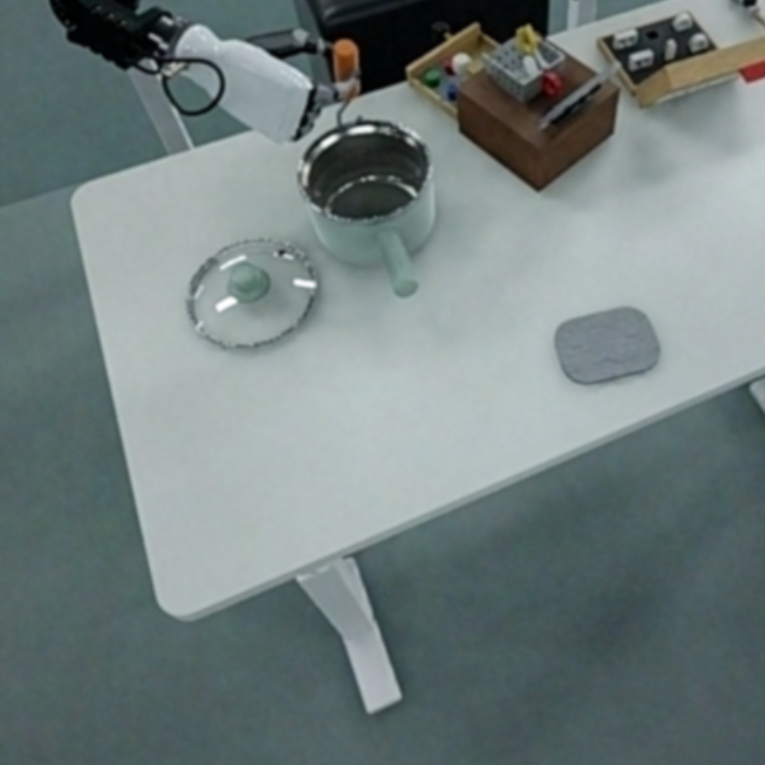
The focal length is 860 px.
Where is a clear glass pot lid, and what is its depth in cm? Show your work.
Position in the image: (237, 287)
Edge pixels: (187, 293), (315, 293)
Apparent size = 315 - 187 = 128 px
True size ≈ 15.4 cm
Distance from the camera = focal length · true size / apparent size = 860 · 15.4 / 128 = 103.5 cm
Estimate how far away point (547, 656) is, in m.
1.609
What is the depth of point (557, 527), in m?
1.741
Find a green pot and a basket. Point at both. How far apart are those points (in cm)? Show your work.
Green pot: pixel (373, 197), depth ≈ 110.7 cm
Basket: pixel (527, 42), depth ≈ 111.3 cm
Gap across the image ≈ 28.3 cm
Depth gap = 111.3 - 110.7 = 0.6 cm
Total distance = √(gap across the image² + depth gap²) = √(28.3² + 0.6²) = 28.3 cm
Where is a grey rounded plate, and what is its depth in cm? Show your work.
Position in the image: (625, 355)
Edge pixels: (558, 357), (655, 333)
Apparent size = √((655 - 558)² + (357 - 333)²) = 100 px
True size ≈ 11.7 cm
Distance from the camera = focal length · true size / apparent size = 860 · 11.7 / 100 = 100.6 cm
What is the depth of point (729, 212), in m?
1.094
